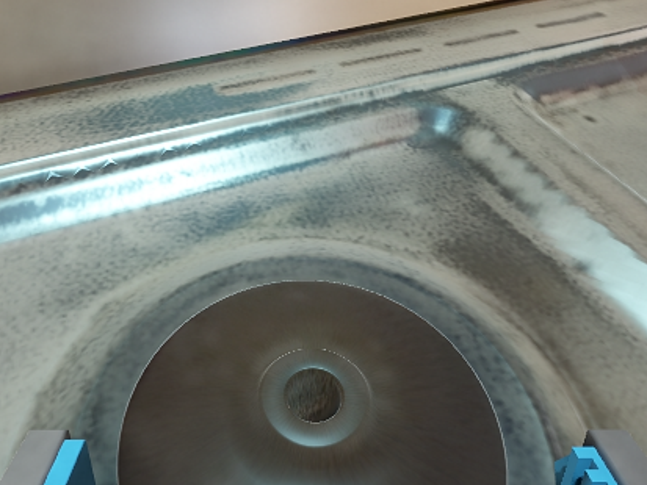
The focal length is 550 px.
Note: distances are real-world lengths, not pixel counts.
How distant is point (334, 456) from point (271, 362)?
2.3 centimetres

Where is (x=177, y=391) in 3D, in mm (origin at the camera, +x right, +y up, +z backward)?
(-31, -31, -116)

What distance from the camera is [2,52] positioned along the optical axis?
0.18 meters

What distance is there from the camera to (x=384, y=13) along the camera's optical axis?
243mm

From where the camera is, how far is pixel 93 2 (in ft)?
0.62

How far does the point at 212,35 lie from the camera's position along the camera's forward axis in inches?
8.42

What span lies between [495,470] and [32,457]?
0.276 ft

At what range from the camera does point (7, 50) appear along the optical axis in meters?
0.18

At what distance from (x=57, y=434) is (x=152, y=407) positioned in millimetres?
34

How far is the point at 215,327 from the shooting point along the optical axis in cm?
12.9

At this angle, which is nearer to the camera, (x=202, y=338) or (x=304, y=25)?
(x=202, y=338)

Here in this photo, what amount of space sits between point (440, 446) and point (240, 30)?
0.572ft

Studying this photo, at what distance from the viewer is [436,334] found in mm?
135

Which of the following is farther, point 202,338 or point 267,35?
point 267,35

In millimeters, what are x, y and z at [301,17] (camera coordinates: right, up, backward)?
(-10, 94, -227)

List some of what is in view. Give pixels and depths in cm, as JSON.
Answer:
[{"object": "dark burner cap", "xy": [392, 479], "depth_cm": 10.4}]

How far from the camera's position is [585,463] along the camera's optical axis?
0.279 ft
